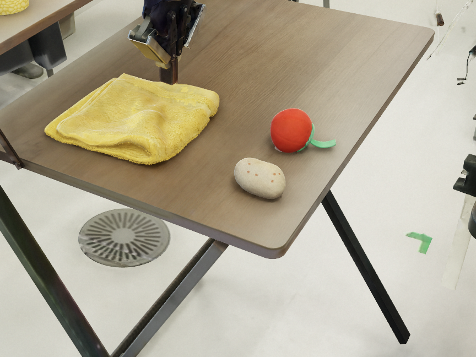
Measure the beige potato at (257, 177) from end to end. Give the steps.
Real size ≈ 6.1 cm
Edges: (234, 170), (285, 186)
Size in the image = √((285 - 234)² + (186 - 170)²) = 53 px
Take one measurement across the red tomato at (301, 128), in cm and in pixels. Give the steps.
Real size ≈ 4.8 cm
Edges: (299, 109), (304, 148)
Size in the image = √((304 - 299)² + (148 - 109)²) = 39 px
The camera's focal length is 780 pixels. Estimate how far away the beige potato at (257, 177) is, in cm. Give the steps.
Depth = focal length × real size / size in the image = 780 × 6.1 / 53 = 89.8 cm
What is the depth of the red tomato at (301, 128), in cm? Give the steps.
Depth = focal length × real size / size in the image = 780 × 4.8 / 39 = 96.0 cm
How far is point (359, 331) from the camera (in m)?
1.649
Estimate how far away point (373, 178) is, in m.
2.125
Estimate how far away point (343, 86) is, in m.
1.107
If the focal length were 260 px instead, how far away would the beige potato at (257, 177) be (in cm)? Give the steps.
Depth = focal length × real size / size in the image = 260 × 6.1 / 53 = 29.9 cm
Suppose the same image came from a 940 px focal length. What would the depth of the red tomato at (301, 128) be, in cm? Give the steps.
Depth = focal length × real size / size in the image = 940 × 4.8 / 39 = 115.7 cm
